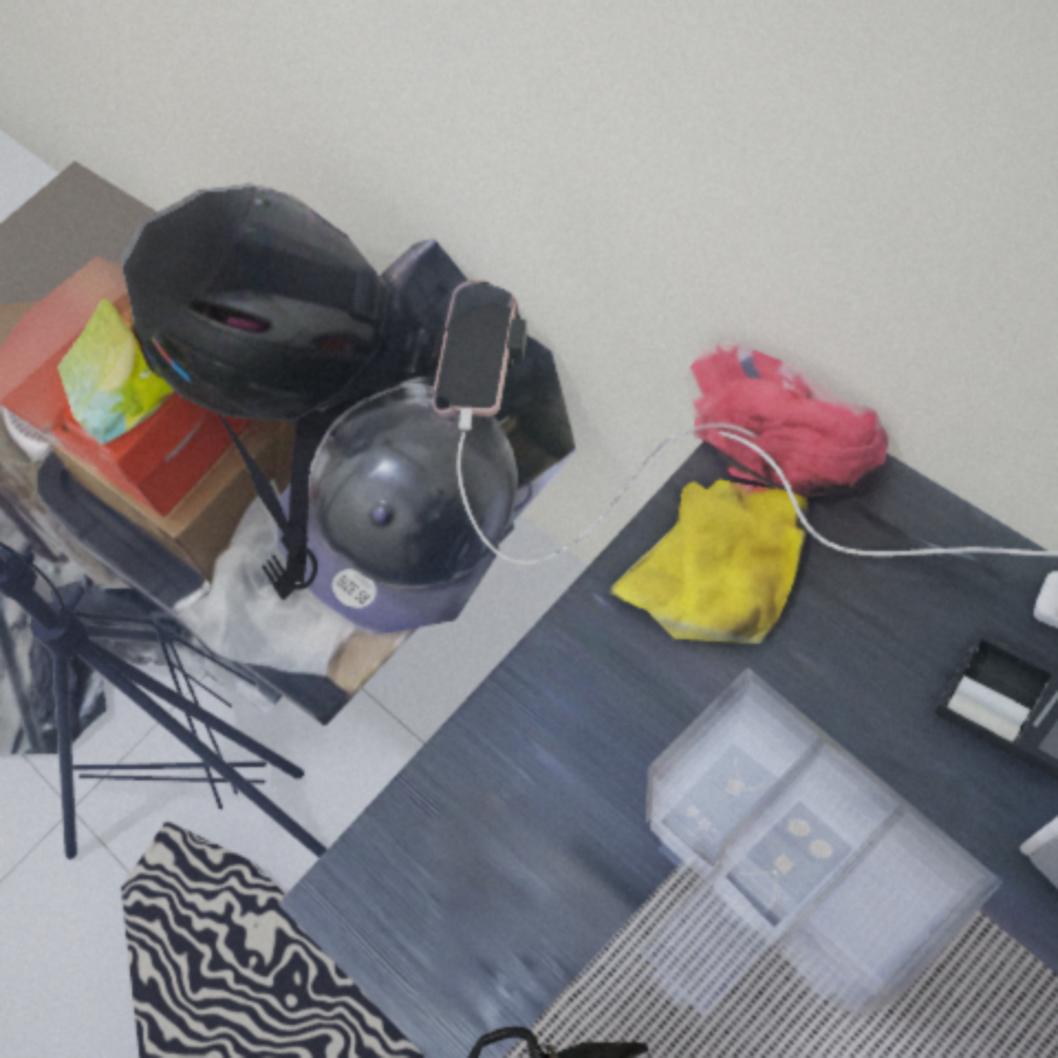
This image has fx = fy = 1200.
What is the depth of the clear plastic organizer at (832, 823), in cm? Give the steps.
Real size ≈ 19.2 cm
Edge pixels: (676, 1002), (870, 771)
Size in the image = √((870 − 676)² + (1002 − 771)²) = 302 px
Distance from the camera = focal length × real size / size in the image = 1200 × 19.2 / 302 = 76.3 cm
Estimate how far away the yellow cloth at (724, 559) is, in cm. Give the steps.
Real size ≈ 14.8 cm
Edge pixels: (672, 635), (773, 489)
Size in the image = √((773 − 672)² + (635 − 489)²) = 178 px
Distance from the camera = focal length × real size / size in the image = 1200 × 14.8 / 178 = 99.8 cm
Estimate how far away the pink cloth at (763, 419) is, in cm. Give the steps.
Real size ≈ 17.3 cm
Edge pixels: (685, 389), (881, 466)
Size in the image = √((881 − 685)² + (466 − 389)²) = 211 px
Distance from the camera = focal length × real size / size in the image = 1200 × 17.3 / 211 = 98.4 cm
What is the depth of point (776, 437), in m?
0.960
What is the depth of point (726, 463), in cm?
99.3
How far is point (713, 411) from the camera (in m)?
1.005
